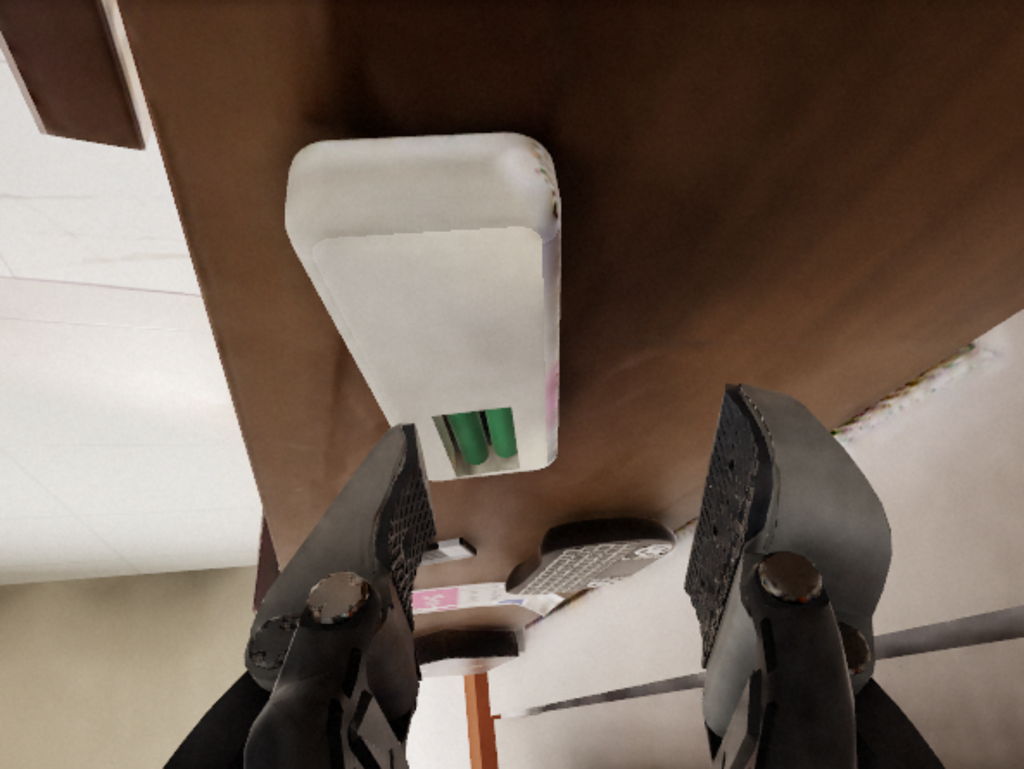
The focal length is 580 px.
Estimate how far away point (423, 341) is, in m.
0.140
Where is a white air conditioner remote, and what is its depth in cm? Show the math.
Position in the image: (413, 263)
Endpoints: (328, 312), (559, 302)
Size in pixels = √((559 − 328)² + (312 − 302)²) = 231 px
Actual size ≈ 5.1 cm
Depth = focal length × actual size / size in pixels = 580 × 5.1 / 231 = 12.8 cm
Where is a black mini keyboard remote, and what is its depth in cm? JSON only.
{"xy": [617, 543], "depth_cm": 35.6}
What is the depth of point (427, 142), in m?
0.114
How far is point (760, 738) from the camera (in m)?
0.064
